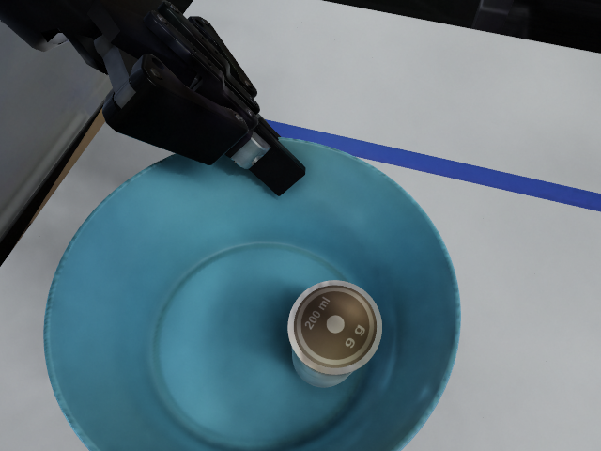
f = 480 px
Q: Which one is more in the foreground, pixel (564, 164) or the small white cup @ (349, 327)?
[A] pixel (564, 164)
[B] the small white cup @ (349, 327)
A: [B]
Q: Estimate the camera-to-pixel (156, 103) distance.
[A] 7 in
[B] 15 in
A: [A]
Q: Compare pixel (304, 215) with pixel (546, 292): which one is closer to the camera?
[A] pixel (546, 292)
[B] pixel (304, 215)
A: [B]
